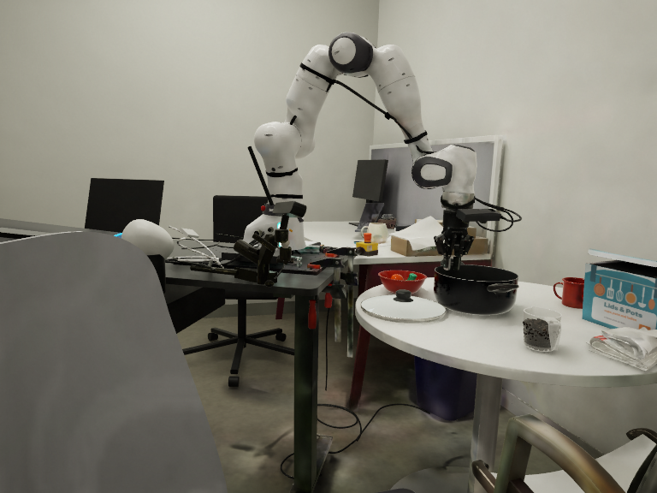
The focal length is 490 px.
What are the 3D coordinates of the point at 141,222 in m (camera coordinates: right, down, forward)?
(-0.474, -0.062, 1.243)

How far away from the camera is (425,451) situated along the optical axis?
2.032 meters

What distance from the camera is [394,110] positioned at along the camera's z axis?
4.475 ft

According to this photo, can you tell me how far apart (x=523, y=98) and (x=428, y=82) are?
2.934 feet

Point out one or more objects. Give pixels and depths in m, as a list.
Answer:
- swivel chair (241, 334): 2.896 m
- folded towel (606, 348): 1.133 m
- red cup (575, 294): 1.499 m
- clear container (535, 320): 1.118 m
- pot lid (407, 303): 1.384 m

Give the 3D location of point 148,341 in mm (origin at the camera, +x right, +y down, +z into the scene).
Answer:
(-217, 115, 590)

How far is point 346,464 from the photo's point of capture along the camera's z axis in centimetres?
192.8

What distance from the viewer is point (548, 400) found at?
7.149 feet

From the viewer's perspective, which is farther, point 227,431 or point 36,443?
point 227,431

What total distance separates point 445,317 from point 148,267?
954 millimetres

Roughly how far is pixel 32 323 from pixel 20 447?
115 millimetres

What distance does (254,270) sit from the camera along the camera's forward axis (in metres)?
1.306

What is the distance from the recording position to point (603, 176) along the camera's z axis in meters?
1.885

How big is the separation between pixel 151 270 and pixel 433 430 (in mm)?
1909

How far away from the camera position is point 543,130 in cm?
216.8

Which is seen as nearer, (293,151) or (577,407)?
(293,151)

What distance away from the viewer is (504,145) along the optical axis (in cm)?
241.3

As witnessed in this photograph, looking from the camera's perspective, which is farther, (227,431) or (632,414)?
(227,431)
